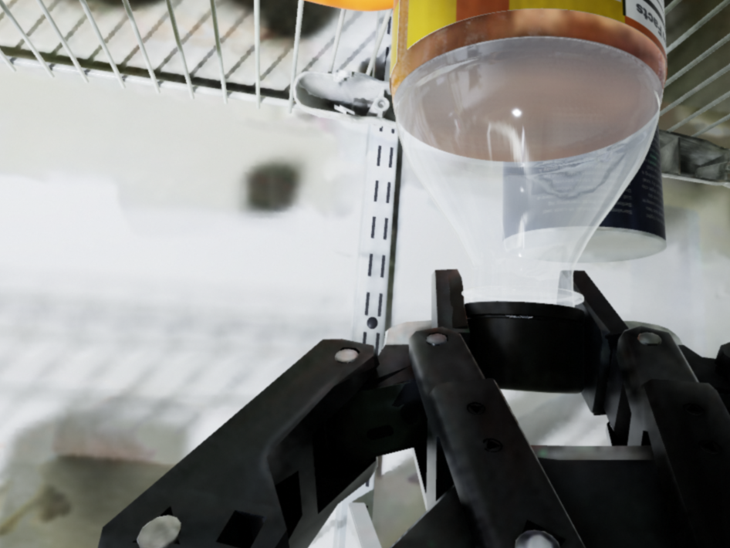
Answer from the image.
How much farther from the viewer is pixel (x=56, y=390) than pixel (x=508, y=352)? -> 320mm
I'd like to know which is nearer the camera: the bottle @ (x=571, y=22) or pixel (x=655, y=170). -> The bottle @ (x=571, y=22)
Measure the bottle @ (x=571, y=22) to pixel (x=655, y=170), straight line. -> 197mm
For this image, determine the depth of pixel (x=351, y=436). -> 119mm
What distance is pixel (x=97, y=73) from the camera at? -> 463mm
Depth to pixel (x=163, y=49), please. -> 509mm
Camera-to-pixel (x=415, y=438) range? -> 123mm
